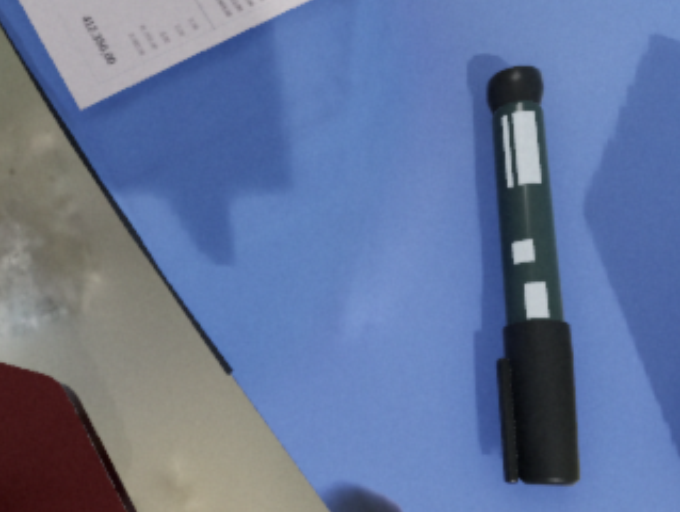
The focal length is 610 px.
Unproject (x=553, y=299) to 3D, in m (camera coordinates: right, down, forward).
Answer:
(0.060, 0.014, 0.190)

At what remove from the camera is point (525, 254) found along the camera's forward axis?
0.19m

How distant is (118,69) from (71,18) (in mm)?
28

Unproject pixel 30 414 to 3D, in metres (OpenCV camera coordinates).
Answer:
(-0.534, 0.273, 0.953)

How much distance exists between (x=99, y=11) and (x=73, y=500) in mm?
928

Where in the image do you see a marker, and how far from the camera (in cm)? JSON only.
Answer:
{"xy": [548, 365], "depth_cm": 18.1}

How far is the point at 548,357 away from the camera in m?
0.18

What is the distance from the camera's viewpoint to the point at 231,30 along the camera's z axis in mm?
223

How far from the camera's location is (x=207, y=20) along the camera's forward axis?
8.79 inches

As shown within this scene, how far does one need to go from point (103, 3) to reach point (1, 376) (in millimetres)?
952

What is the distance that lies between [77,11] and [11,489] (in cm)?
95.3

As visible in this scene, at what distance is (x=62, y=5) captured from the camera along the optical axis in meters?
0.22

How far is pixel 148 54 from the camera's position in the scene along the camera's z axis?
21.5 centimetres

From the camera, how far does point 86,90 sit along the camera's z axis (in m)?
0.21

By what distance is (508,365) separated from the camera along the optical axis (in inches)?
7.33
